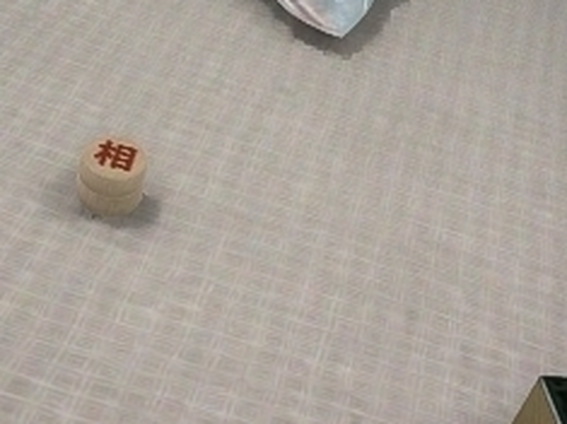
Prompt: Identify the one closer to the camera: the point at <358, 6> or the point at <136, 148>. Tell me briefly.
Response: That would be the point at <136, 148>.

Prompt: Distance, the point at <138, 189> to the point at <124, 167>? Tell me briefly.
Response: I get 1.3 cm.

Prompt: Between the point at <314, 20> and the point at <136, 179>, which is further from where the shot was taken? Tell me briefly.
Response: The more distant is the point at <314, 20>.

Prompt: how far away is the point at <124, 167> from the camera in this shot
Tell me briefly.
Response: About 37.8 cm.

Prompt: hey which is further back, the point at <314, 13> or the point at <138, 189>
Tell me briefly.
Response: That would be the point at <314, 13>.

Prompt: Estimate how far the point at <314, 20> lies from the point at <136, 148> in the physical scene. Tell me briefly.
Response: approx 14.3 cm

